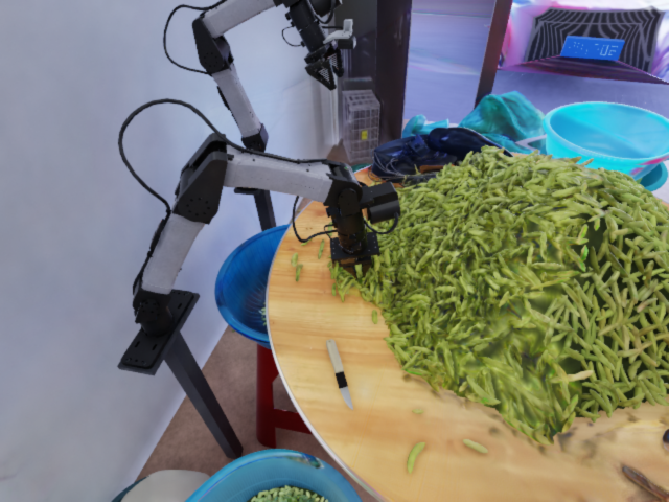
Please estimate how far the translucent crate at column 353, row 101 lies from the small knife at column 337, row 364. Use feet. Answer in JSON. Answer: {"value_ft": 6.9}
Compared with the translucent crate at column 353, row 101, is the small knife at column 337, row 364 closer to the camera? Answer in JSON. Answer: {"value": true}
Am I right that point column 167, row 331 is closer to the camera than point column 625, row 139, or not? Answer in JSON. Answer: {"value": true}
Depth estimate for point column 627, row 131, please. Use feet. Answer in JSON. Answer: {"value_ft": 5.1}
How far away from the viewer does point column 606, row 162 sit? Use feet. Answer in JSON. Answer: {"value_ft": 4.3}
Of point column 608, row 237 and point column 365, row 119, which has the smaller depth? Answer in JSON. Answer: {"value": "point column 608, row 237"}
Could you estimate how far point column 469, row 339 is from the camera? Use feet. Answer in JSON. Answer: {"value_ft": 2.5}
